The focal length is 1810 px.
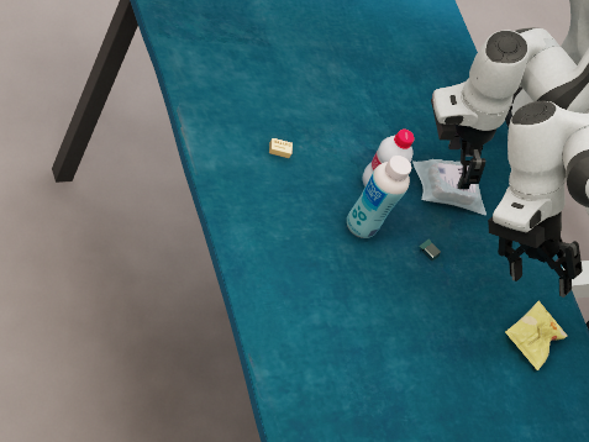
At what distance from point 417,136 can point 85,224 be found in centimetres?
88.0

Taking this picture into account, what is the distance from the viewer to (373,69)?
3488mm

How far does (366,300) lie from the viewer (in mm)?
3155

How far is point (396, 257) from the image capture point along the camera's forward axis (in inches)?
127.39

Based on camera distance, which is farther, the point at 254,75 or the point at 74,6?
the point at 74,6

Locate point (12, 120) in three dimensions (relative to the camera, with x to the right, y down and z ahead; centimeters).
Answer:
(-62.8, -22.4, 404.5)

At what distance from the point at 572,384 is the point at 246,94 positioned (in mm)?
790

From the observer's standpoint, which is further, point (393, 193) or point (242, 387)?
point (242, 387)

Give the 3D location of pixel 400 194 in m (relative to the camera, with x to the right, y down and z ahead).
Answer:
(0.183, -0.046, 3.126)

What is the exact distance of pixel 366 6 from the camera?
3.583 meters

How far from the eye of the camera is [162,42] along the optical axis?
10.958 ft

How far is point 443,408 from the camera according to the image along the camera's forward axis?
3.079m

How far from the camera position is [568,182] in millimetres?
2801

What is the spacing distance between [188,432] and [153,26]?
2.893 ft

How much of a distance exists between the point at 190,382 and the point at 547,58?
1.145 m

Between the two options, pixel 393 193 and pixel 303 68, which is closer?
pixel 393 193

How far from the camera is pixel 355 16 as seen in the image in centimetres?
355.5

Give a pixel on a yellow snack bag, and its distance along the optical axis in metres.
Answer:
(535,327), 3.213 metres
